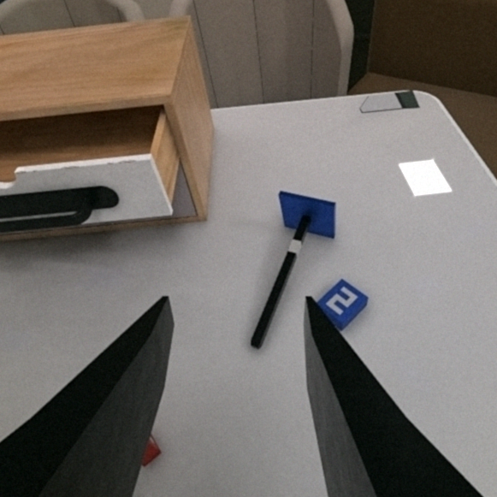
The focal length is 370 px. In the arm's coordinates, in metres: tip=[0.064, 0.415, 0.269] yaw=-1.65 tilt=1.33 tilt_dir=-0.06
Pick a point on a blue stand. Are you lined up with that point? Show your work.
Blue stand: pixel (293, 210)
Spot straight below the gripper: (288, 496)
Gap right in the picture ≈ 0.020 m
Gap up in the picture ≈ 0.317 m
Picture right, in the arm's axes = (cos(yaw), sin(yaw)) = (cos(-1.65), sin(-1.65)) = (-0.079, -0.997)
Picture up, in the arm's axes = (-sin(yaw), cos(yaw)) = (0.997, -0.079)
Move = gap right × picture right + gap up × picture up = 0.020 × (-0.079, -0.997) + 0.317 × (0.997, -0.079) = (0.314, -0.045) m
Target = tip + move = (0.064, 0.415) + (0.314, -0.045) = (0.378, 0.370) m
Length of the move = √(0.314² + (-0.045)²) = 0.317 m
Lined up (within 0.02 m)? 0.317 ≥ 0.02, so no
